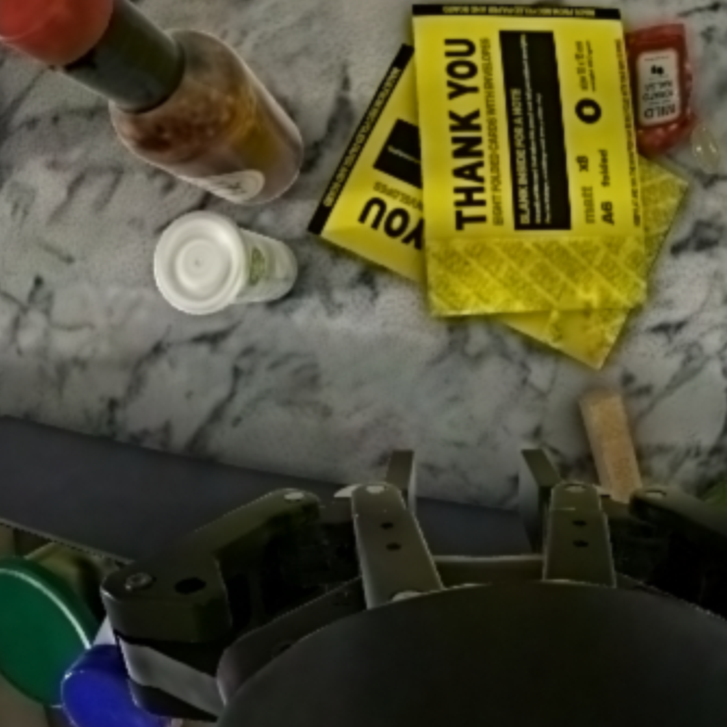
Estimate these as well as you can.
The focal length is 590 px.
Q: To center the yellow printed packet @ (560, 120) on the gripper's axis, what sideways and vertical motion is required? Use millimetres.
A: Right by 47 mm and up by 138 mm
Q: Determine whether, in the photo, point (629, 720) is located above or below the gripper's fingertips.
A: Below
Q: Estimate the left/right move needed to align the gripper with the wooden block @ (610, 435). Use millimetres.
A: Right by 67 mm
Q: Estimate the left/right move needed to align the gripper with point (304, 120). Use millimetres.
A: Left by 73 mm
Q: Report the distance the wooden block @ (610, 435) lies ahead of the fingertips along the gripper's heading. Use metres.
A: Roughly 0.071 m
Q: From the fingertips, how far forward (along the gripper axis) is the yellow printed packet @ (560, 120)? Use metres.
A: Roughly 0.094 m
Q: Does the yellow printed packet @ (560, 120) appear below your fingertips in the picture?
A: No
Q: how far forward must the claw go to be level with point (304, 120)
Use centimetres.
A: Roughly 9.8 cm
